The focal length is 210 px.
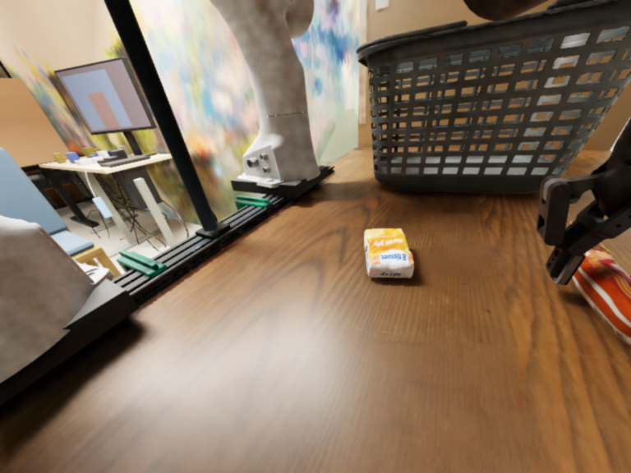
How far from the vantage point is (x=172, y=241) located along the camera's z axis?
1397 mm

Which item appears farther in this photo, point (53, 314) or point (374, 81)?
point (374, 81)

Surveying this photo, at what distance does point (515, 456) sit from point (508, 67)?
2.380 feet

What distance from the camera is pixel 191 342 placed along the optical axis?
0.217 meters

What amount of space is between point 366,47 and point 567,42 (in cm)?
45.3

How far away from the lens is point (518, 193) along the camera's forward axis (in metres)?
0.427

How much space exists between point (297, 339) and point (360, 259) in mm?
145

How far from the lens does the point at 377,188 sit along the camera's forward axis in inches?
21.26

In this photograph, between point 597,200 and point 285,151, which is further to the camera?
point 285,151

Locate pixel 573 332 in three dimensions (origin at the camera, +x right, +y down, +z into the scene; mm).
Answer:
(231, 86, 189)

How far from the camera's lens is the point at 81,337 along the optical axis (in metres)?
0.195

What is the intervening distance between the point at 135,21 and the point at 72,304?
12.24 inches

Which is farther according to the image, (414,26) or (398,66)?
(414,26)

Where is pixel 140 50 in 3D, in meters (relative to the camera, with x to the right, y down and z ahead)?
(-0.204, -0.217, 0.246)

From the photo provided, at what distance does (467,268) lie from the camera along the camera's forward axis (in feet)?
0.883

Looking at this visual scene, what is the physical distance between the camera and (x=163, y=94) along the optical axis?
0.889ft

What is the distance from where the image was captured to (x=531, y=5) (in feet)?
0.474
